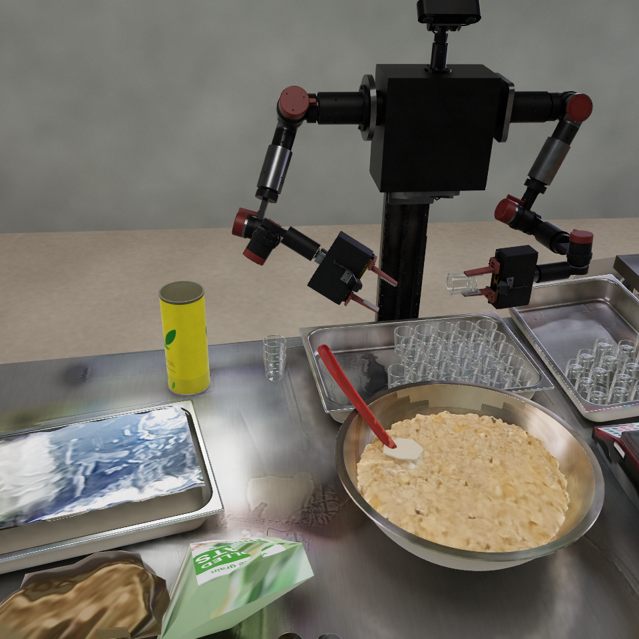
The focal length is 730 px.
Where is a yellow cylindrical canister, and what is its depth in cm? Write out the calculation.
Location: (190, 360)
Edges: (180, 280), (188, 395)
Apparent size = √((188 - 180)² + (395 - 280)²) = 115 px
Actual size ≈ 25.7 cm
Distance from the camera = focal length · actual size / apparent size = 730 · 25.7 / 115 = 163.1 cm
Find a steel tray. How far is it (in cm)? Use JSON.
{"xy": [56, 509], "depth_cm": 124.6}
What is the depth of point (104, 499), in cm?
126.2
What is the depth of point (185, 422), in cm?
144.0
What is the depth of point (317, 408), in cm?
158.9
